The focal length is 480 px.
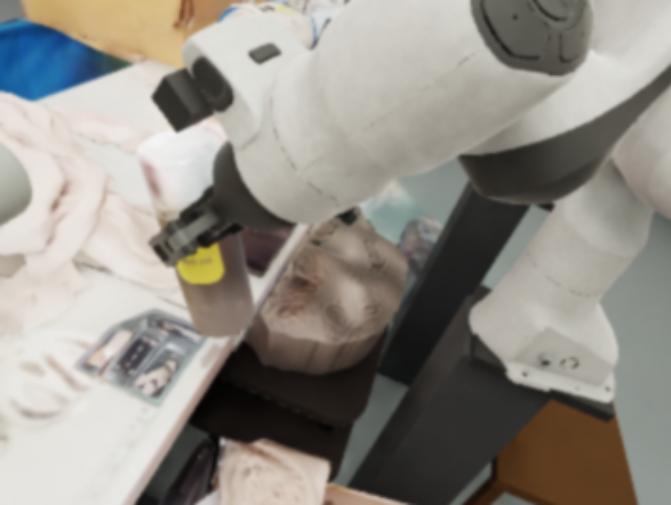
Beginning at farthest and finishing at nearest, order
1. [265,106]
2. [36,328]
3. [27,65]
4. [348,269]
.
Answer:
[27,65]
[348,269]
[36,328]
[265,106]

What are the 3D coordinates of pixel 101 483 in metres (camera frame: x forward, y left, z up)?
(0.416, 0.204, -0.201)

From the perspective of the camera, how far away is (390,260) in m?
1.027

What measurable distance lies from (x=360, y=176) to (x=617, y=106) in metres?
0.155

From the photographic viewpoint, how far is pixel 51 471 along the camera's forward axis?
0.412 m

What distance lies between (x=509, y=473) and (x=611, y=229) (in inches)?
22.64

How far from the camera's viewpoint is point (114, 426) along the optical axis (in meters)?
0.457

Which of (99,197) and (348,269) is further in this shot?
(348,269)

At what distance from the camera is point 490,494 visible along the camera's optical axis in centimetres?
93.9

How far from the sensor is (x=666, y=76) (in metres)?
0.278

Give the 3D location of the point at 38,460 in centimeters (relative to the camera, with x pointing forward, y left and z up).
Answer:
(41.6, 25.8, -18.1)

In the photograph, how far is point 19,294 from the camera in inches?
20.63

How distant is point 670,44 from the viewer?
0.892ft

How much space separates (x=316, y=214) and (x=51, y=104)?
80.0 centimetres

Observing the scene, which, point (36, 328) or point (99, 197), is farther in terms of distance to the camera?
point (99, 197)

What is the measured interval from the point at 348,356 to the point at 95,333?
0.440 m

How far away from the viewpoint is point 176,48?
43.86 inches

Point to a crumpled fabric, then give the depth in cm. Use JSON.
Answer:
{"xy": [80, 205], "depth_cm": 56.3}
